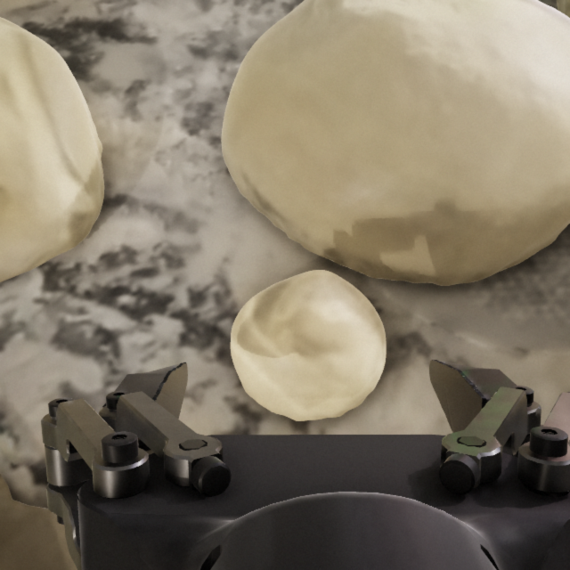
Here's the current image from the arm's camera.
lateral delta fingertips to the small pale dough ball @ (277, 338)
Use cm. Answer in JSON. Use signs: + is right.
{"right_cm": -1.1}
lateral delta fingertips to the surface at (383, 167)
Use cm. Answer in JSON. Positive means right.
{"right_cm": 3.1}
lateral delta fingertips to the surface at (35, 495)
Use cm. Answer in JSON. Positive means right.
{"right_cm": -10.4}
